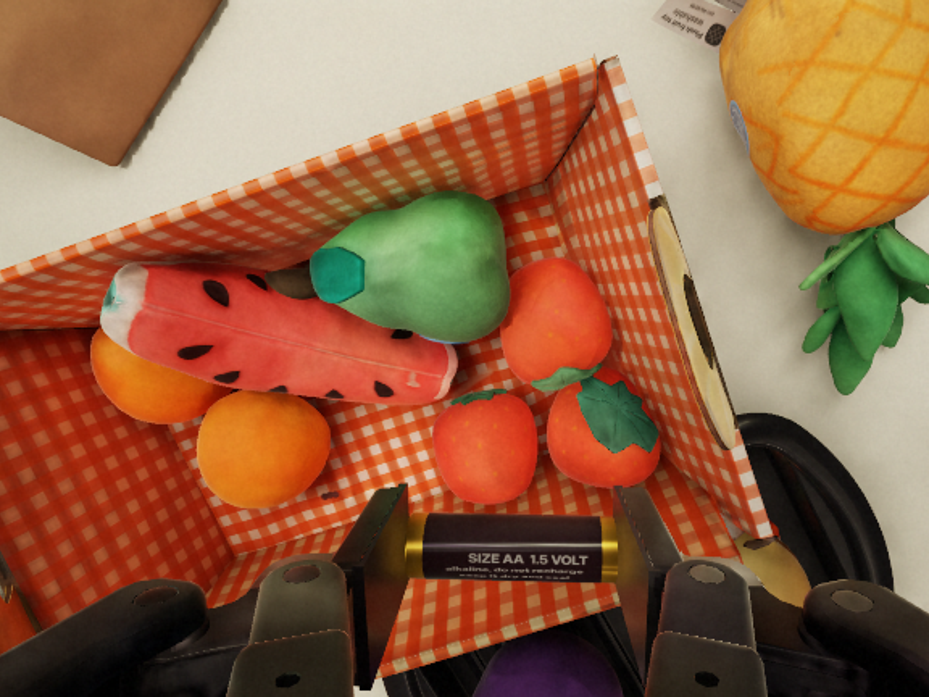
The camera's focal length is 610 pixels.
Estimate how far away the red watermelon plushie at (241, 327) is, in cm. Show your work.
True size ≈ 13.0 cm
Edge pixels: (103, 304), (457, 363)
Apparent size = √((457 - 103)² + (363 - 304)²) = 359 px
Depth = focal length × true size / apparent size = 610 × 13.0 / 359 = 22.1 cm
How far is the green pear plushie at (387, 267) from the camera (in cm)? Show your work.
True size ≈ 7.7 cm
Edge pixels: (309, 267), (506, 267)
Apparent size = 506 - 309 = 197 px
Depth = focal length × true size / apparent size = 610 × 7.7 / 197 = 23.8 cm
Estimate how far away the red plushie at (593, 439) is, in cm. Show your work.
True size ≈ 4.6 cm
Edge pixels: (553, 461), (648, 410)
Apparent size = √((648 - 553)² + (461 - 410)²) = 108 px
Depth = focal length × true size / apparent size = 610 × 4.6 / 108 = 26.0 cm
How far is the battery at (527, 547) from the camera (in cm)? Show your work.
True size ≈ 4.5 cm
Edge pixels: (405, 545), (617, 549)
Apparent size = √((617 - 405)² + (549 - 545)²) = 212 px
Depth = focal length × true size / apparent size = 610 × 4.5 / 212 = 12.9 cm
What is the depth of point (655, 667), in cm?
6.4
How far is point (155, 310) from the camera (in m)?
0.203
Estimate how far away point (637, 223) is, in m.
0.205
